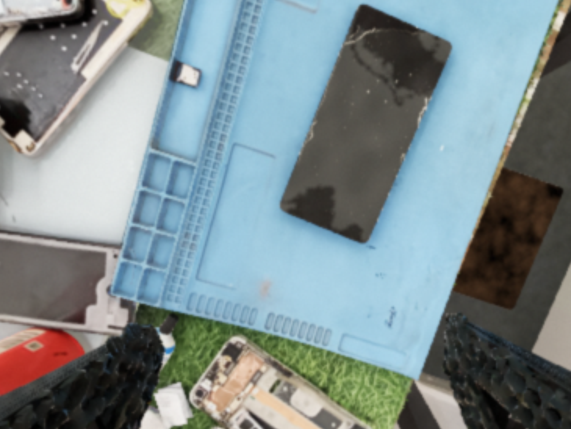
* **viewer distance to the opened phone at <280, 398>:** 24.0 centimetres
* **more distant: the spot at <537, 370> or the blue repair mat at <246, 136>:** The blue repair mat at <246, 136>
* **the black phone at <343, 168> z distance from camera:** 22.2 centimetres
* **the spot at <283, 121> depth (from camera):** 23.3 centimetres
